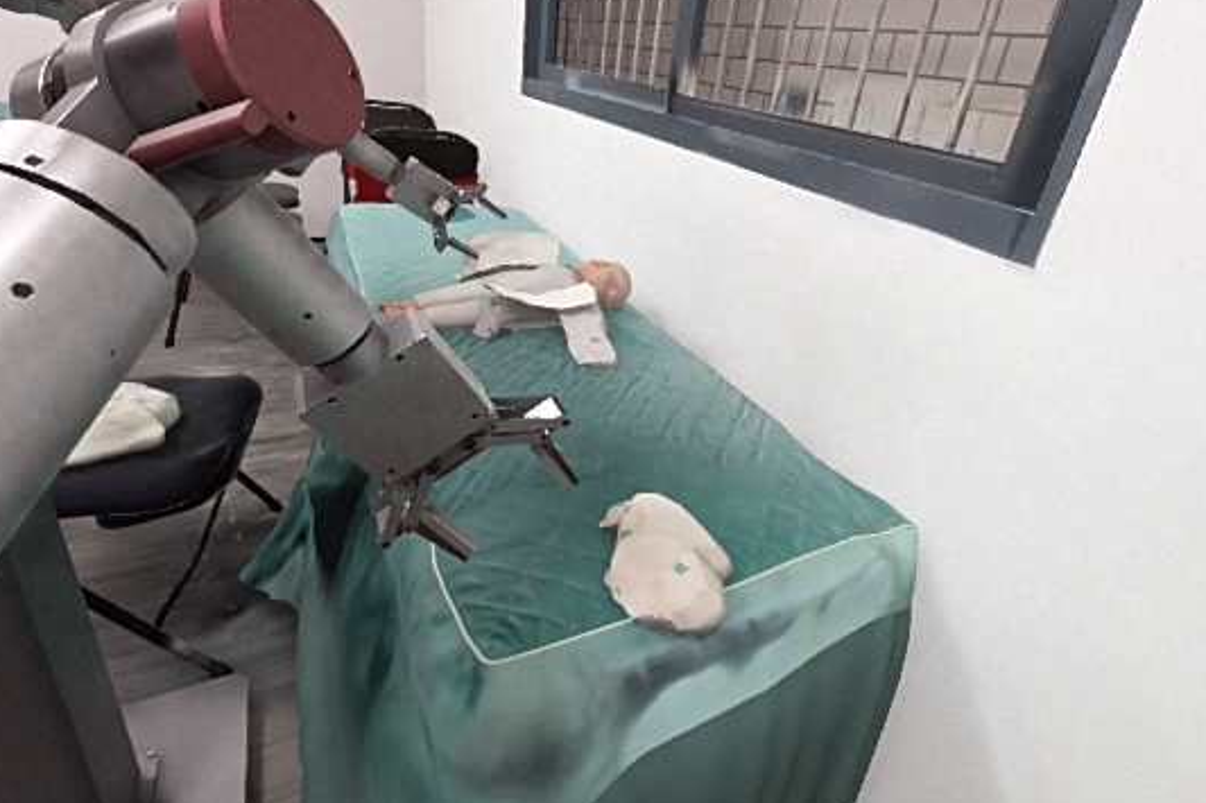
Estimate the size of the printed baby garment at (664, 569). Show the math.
Real span ≈ 17.2 cm
Edge pixels: (608, 513), (719, 624)
Span in the image = √((719 − 608)² + (624 − 513)²) = 157 px
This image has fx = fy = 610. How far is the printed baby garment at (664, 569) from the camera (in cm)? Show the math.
Depth = focal length × real span ÷ span in the image = 610 × 17.2 ÷ 157 = 66.8 cm
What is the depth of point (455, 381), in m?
0.374
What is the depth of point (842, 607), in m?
0.729
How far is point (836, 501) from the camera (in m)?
0.832
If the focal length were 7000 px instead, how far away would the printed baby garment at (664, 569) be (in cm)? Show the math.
Depth = focal length × real span ÷ span in the image = 7000 × 17.2 ÷ 157 = 766.9 cm
